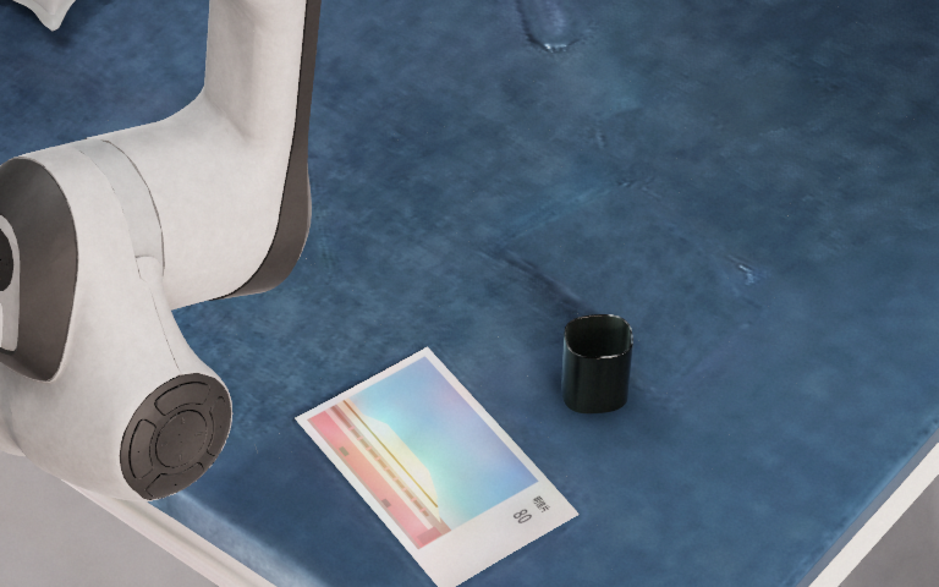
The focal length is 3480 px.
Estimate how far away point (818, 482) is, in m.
1.92
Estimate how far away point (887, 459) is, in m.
1.93
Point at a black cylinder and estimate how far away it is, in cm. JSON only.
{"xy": [605, 367], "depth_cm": 191.2}
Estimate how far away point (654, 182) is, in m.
2.06
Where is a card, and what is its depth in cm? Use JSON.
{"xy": [484, 478], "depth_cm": 191.1}
